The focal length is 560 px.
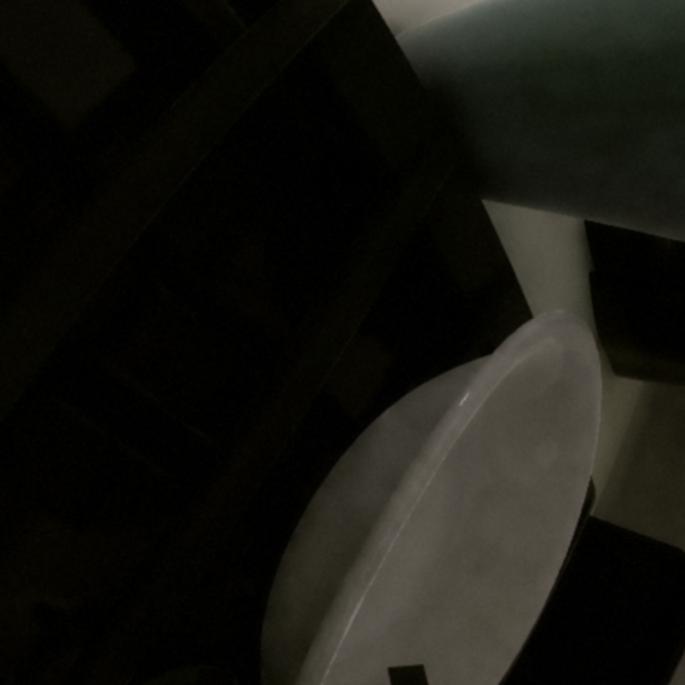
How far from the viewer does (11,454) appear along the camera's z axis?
0.422 ft

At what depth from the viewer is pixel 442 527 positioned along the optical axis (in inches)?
6.48

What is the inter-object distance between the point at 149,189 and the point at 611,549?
1.090ft

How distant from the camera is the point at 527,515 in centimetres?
17.1

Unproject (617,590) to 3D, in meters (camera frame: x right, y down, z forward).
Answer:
(0.166, 0.149, 0.287)

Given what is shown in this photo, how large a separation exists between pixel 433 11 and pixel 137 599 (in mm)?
194

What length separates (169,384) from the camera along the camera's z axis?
139 mm

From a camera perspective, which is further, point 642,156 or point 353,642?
point 353,642

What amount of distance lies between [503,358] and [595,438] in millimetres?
94

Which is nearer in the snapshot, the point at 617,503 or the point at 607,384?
the point at 607,384

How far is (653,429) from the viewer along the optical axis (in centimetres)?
44.8

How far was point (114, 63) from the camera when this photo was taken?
10.2 cm

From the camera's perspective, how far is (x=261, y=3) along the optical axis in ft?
0.318

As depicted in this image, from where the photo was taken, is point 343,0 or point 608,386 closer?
point 343,0

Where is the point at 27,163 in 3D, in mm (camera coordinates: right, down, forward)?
(-67, -38, 102)

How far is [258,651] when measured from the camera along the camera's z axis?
204 mm
